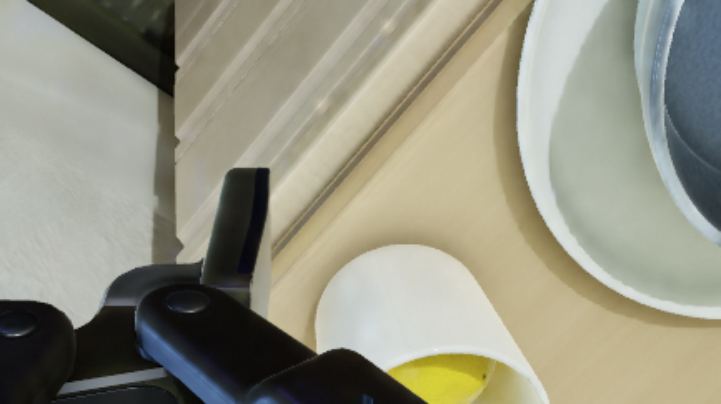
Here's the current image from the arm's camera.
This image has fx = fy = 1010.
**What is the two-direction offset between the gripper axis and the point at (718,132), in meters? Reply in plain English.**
The alignment correction needed for the point at (718,132) in gripper coordinates is 0.127 metres to the right and 0.090 metres down.

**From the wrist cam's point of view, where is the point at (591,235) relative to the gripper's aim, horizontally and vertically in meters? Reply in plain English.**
Getting the TCP in line with the point at (591,235) takes 0.084 metres to the right and 0.148 metres down.

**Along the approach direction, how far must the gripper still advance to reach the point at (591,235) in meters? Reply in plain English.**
The forward offset of the point at (591,235) from the gripper's fingertips along the gripper's pointing direction is 0.269 metres.

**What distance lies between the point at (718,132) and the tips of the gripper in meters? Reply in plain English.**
The point at (718,132) is located 0.298 metres from the end effector's fingertips.

